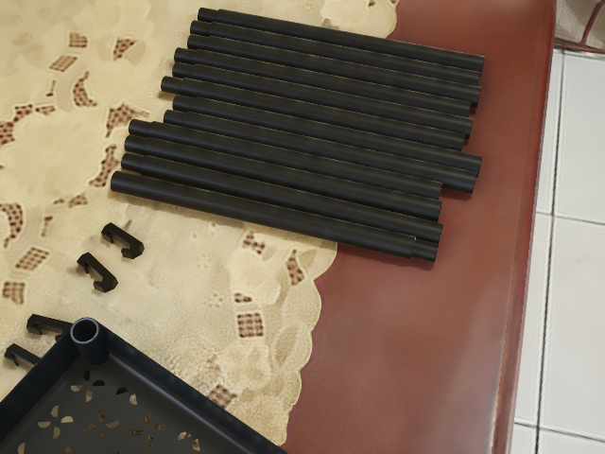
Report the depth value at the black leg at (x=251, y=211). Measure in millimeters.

614 mm.

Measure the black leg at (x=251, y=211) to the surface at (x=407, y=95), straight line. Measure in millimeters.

Approximately 162 mm.

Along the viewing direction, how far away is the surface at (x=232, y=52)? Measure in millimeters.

705 mm or so.

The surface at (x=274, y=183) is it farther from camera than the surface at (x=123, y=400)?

Yes.

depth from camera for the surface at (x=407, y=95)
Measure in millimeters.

Around 670 mm.

